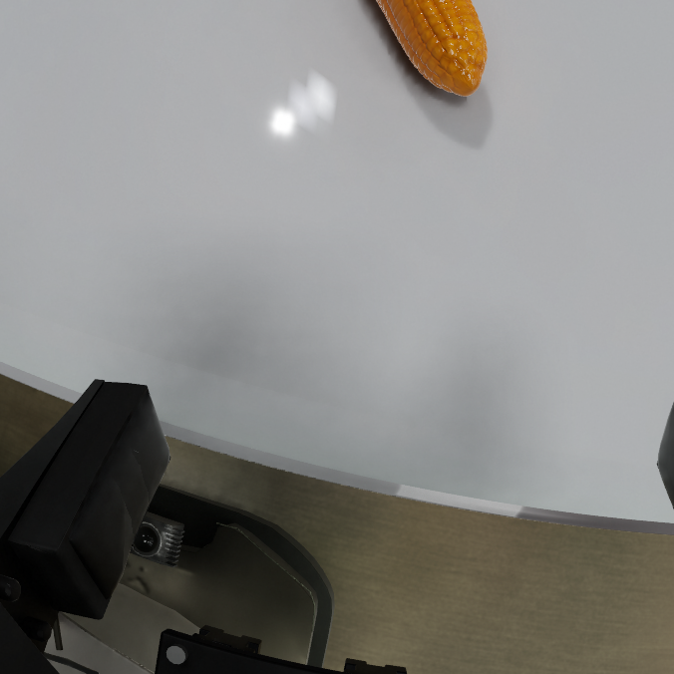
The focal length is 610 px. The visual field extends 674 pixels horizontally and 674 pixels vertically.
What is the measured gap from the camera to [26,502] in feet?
0.29

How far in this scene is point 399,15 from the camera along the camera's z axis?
0.865ft

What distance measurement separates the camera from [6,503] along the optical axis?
0.09m

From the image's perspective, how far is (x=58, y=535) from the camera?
85 millimetres

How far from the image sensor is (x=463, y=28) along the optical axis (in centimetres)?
25.0

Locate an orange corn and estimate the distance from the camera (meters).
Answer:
(450, 22), 0.249 meters

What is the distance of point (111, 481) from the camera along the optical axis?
98 mm

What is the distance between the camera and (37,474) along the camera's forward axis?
0.311 ft

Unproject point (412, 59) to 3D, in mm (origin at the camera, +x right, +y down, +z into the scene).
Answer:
(34, -133, 270)

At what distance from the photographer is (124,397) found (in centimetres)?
11.4
